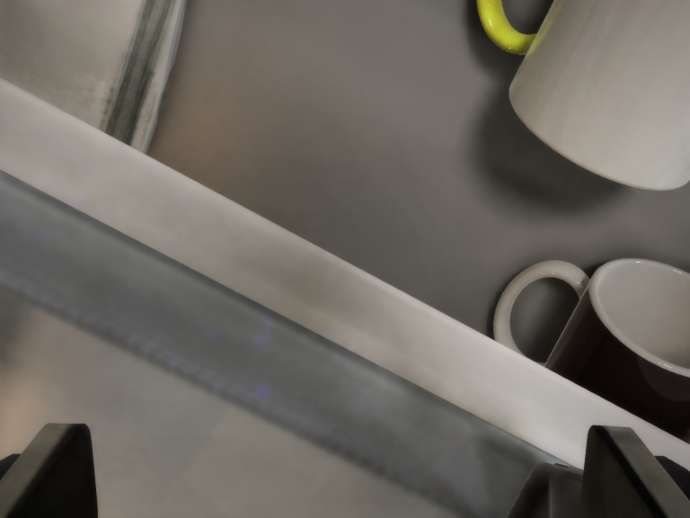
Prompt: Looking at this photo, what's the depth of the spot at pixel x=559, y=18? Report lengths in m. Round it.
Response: 0.27 metres

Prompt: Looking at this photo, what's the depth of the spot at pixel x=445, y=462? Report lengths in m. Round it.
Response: 0.23 metres

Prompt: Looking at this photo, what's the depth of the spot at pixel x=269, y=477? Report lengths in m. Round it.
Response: 0.23 metres

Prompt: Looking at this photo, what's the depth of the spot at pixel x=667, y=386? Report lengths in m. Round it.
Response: 0.33 metres

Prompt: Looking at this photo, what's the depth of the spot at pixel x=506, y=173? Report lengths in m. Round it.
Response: 0.38 metres

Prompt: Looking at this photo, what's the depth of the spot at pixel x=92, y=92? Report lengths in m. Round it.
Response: 0.34 metres

